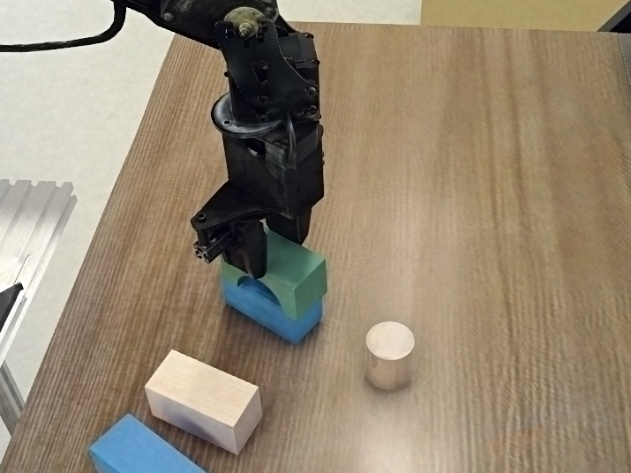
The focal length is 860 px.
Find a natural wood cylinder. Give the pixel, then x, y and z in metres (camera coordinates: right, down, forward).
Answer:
(389,358), at (0.043, 0.070, 0.495)

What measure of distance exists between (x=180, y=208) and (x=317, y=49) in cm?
23.0

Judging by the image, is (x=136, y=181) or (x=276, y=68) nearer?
(x=276, y=68)

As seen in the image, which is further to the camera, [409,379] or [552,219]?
[552,219]

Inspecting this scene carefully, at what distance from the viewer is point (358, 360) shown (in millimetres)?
532

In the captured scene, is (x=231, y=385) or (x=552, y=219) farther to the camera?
(x=552, y=219)

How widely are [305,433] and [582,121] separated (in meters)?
0.360

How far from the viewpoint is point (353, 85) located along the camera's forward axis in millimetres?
738

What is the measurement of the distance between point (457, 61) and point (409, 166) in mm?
150

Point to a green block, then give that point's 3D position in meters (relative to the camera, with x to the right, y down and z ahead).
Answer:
(294, 264), at (-0.013, 0.016, 0.507)

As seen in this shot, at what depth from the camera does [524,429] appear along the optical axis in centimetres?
49.4

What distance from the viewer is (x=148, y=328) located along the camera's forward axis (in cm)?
55.6

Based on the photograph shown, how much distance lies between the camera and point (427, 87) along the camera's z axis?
2.400 ft

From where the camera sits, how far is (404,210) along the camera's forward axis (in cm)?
62.6

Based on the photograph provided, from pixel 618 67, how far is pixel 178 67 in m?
0.385

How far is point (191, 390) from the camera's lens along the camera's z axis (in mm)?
485

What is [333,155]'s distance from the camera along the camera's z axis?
67.2 centimetres

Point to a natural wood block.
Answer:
[191, 394]

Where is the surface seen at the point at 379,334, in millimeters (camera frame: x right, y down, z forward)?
(38, 58, 508)

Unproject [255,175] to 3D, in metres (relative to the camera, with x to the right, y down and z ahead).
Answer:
(-0.031, -0.032, 0.448)
